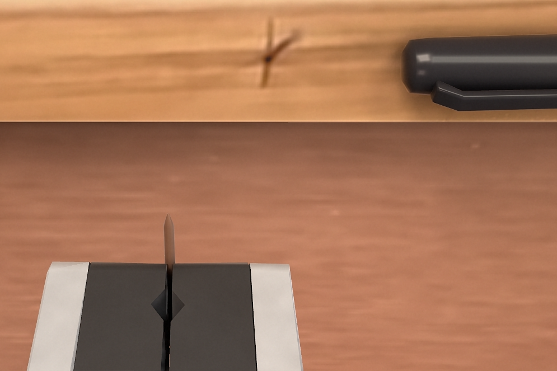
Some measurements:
gap between jaw tips and the writing implement near x=483, y=65 (centimetres)? Round it.
Answer:
about 6 cm
